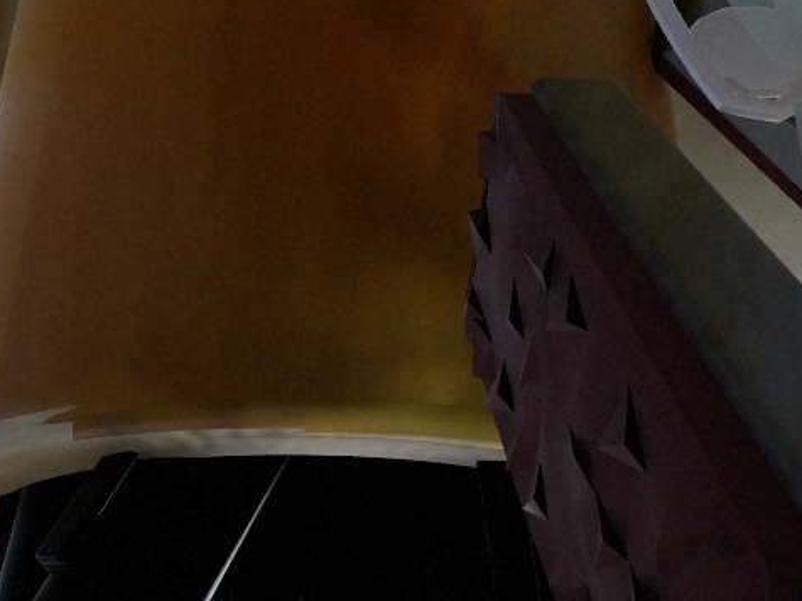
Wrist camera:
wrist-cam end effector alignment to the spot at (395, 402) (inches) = 1 right and 1 down
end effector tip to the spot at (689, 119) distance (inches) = 9
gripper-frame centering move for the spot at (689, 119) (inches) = 4 right and 3 down
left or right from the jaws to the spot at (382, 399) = right
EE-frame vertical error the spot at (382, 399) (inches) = 1 down
